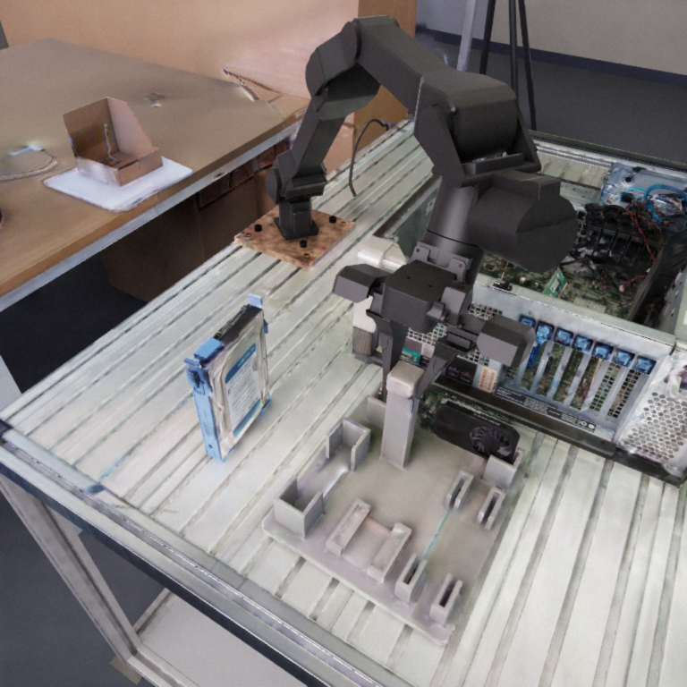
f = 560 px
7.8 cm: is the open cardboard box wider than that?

Yes

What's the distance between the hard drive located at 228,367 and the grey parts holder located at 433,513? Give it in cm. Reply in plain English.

approx 26.2 cm

